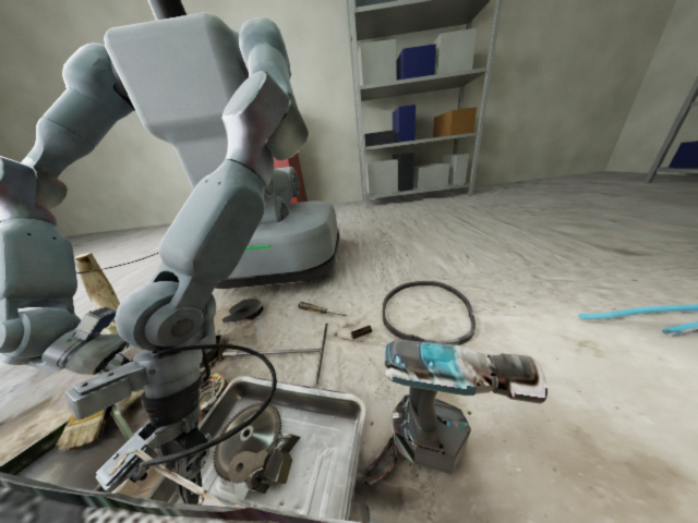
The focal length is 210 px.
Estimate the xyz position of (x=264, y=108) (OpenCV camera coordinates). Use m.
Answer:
(-0.127, -0.230, 0.308)

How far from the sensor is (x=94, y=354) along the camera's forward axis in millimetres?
417

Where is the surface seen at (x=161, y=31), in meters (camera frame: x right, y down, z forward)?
(-0.417, -0.514, 0.457)

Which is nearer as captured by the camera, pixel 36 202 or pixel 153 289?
pixel 153 289

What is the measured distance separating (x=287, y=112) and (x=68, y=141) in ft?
1.993

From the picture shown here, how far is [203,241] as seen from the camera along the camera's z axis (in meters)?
0.275

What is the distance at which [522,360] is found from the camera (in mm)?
241

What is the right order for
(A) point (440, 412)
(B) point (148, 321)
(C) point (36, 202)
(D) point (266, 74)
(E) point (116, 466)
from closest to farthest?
(E) point (116, 466)
(B) point (148, 321)
(D) point (266, 74)
(A) point (440, 412)
(C) point (36, 202)

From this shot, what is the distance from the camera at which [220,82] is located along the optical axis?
49.7cm

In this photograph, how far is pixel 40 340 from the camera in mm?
393

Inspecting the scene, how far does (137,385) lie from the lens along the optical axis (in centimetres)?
25.7

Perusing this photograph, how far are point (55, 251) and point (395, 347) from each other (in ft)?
2.487

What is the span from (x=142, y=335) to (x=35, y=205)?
0.538 m

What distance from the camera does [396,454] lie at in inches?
13.75

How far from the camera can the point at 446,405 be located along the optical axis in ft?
1.189

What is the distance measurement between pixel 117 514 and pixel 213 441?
0.103 m

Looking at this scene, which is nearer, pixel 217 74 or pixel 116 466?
pixel 116 466
